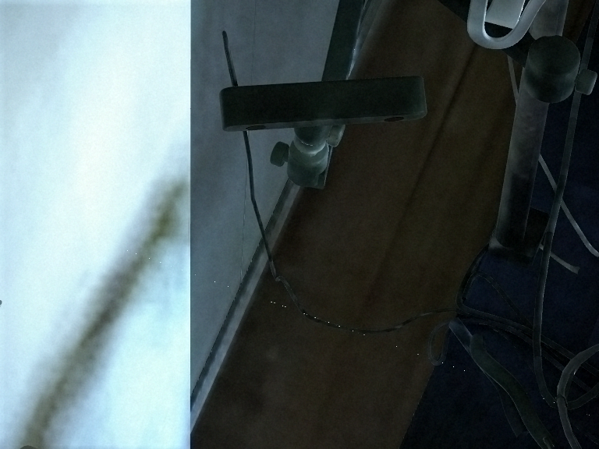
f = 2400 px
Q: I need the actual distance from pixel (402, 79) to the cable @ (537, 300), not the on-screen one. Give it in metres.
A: Somewhere around 0.51 m.
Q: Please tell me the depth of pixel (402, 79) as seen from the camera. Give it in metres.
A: Around 2.02 m.
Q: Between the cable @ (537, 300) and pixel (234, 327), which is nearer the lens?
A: That would be the cable @ (537, 300).
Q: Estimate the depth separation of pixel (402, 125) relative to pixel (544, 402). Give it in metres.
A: It's 1.02 m farther away.
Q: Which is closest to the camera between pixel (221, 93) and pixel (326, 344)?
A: Pixel (221, 93) is the nearer one.
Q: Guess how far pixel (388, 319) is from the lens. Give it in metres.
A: I'd estimate 3.33 m.
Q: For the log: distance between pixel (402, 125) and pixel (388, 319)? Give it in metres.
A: They're about 0.33 m apart.
